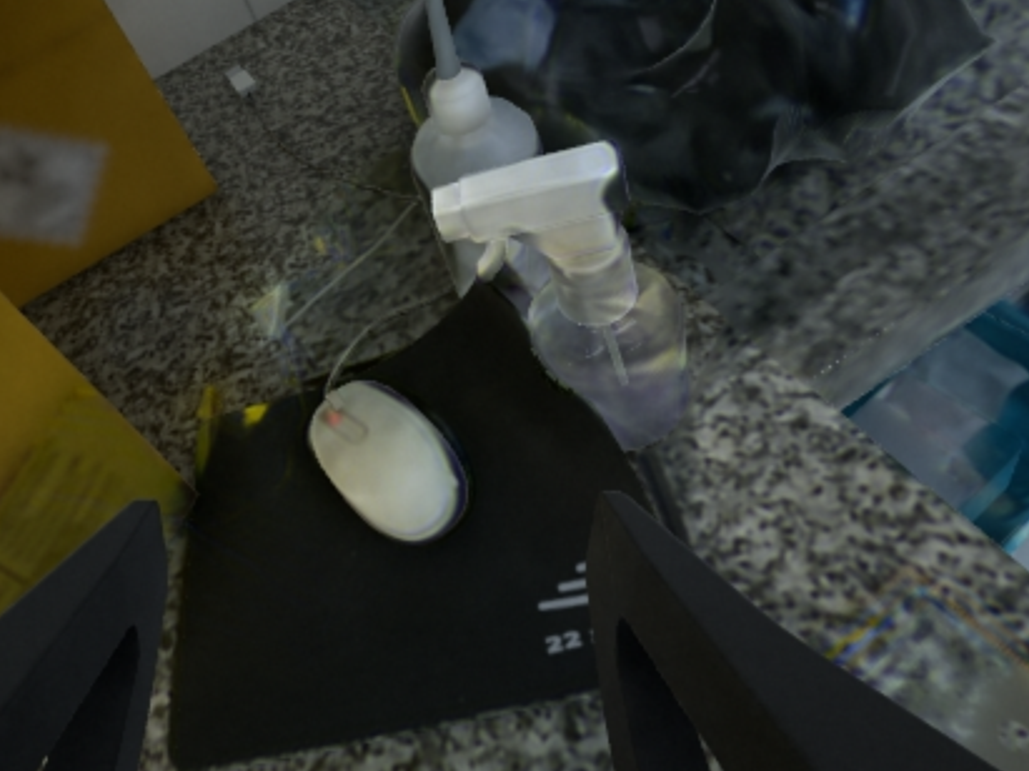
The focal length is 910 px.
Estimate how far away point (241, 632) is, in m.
0.388
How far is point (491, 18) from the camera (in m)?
0.450
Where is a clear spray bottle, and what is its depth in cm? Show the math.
Pixel: (642, 386)
Opposite edges: (553, 374), (685, 343)
Size in pixels = √((685 - 553)² + (374 - 343)²) = 136 px
Actual size ≈ 5.2 cm
Distance from the camera = focal length · actual size / size in pixels = 910 · 5.2 / 136 = 34.8 cm
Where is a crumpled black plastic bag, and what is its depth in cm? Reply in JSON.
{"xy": [669, 16], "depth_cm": 46.2}
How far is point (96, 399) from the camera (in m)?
0.376
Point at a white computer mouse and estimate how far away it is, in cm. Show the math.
Pixel: (419, 491)
Opposite edges: (348, 502), (430, 420)
Size in pixels = √((430 - 348)² + (502 - 420)²) = 116 px
Actual size ≈ 5.0 cm
Distance from the camera = focal length · actual size / size in pixels = 910 · 5.0 / 116 = 39.2 cm
